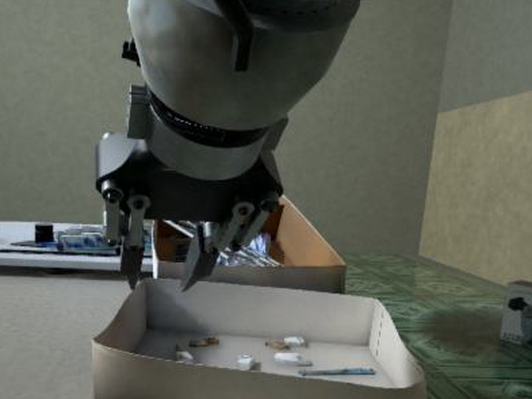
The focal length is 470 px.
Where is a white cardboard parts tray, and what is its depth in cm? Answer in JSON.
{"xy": [136, 363], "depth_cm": 29.1}
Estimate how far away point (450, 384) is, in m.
0.96
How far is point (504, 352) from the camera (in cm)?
115.2
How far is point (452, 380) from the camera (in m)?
0.98
